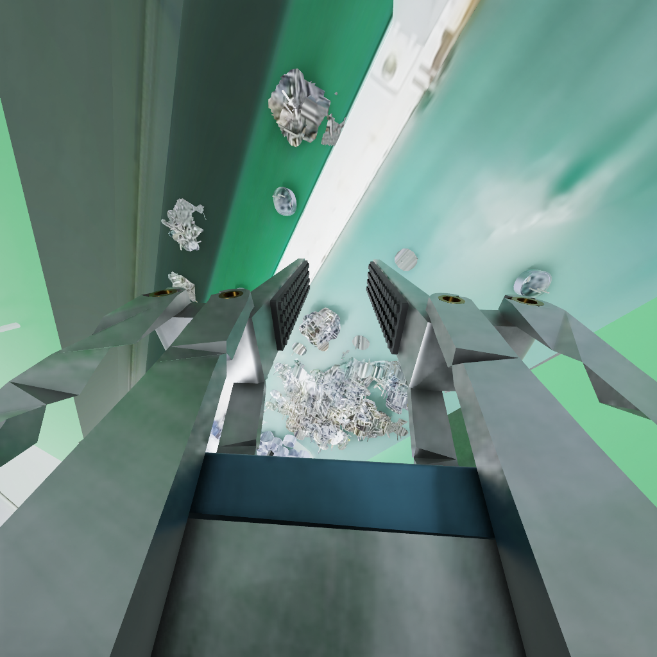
Robot self-check: advance 60mm in gripper direction; still short of the surface at [273, 206]? Return a boolean.
true

to get to the surface at [247, 58], which way does the gripper go and how far on each axis
In mm, please. Use a full sentence.
Expressed in the hand's own frame, the displacement to the surface at [247, 58] is 91mm left, 167mm up and 153mm forward.

In gripper-forward terms, how far away is the surface at [242, 249] from the tips? In mm, please. Use a full sentence.
Depth-wise, along the approach, the surface at [242, 249] lies in front of the fingers by 154mm.

alignment move for the surface at [273, 206]? In mm, please. Use a full sentence.
The in-plane displacement between the gripper axis and the surface at [273, 206] amounts to 81mm left and 47mm up.

sideways move needed to align with the surface at [242, 249]? In mm, please. Use a full sentence.
The sideways correction needed to align the end effector with the surface at [242, 249] is 135mm left.

